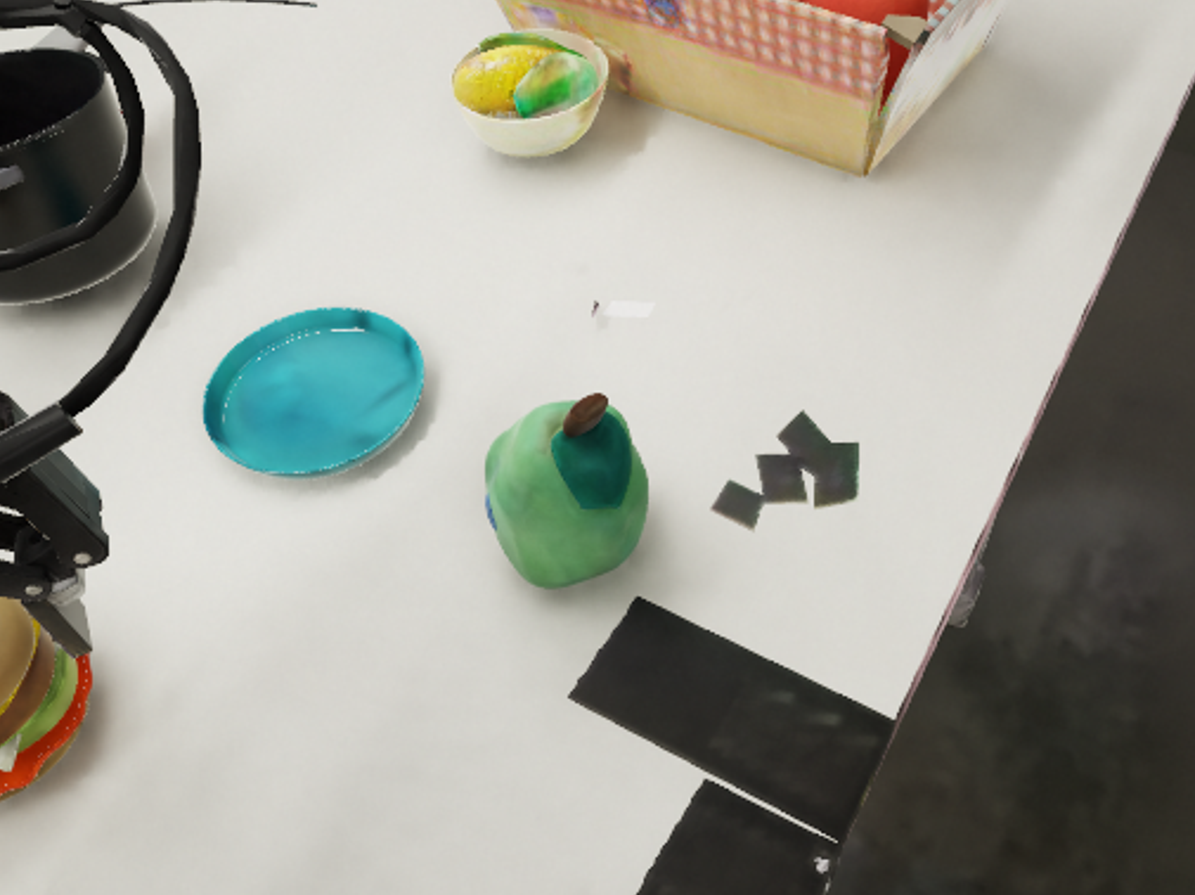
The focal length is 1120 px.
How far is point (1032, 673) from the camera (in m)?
1.237
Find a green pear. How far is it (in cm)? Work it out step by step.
Position in the image: (554, 477)
Opposite edges: (490, 522), (642, 461)
Size in pixels = sqrt((642 - 490)^2 + (522 - 461)^2) = 164 px
Actual size: about 6.1 cm
Depth = focal length * actual size / size in pixels = 1120 * 6.1 / 164 = 41.7 cm
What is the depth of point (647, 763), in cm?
39.4
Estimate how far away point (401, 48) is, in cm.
67.8
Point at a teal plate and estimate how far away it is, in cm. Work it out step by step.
Position in the image: (320, 361)
Opposite edges: (204, 394), (421, 394)
Size in pixels = 421 - 204 = 217 px
Actual size: about 9.7 cm
Depth = focal length * actual size / size in pixels = 1120 * 9.7 / 217 = 50.1 cm
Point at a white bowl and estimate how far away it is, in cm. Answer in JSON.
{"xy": [543, 136], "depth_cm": 57.4}
